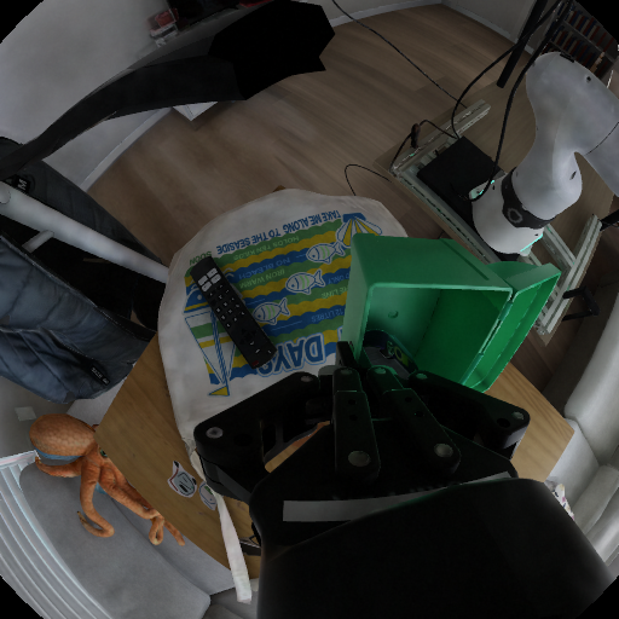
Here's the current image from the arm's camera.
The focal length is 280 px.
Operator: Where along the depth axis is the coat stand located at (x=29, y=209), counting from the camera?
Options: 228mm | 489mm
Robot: 228mm
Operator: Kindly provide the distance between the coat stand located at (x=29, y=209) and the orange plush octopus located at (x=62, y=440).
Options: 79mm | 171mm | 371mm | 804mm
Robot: 804mm
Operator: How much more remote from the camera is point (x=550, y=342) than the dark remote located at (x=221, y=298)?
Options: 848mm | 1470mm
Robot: 848mm
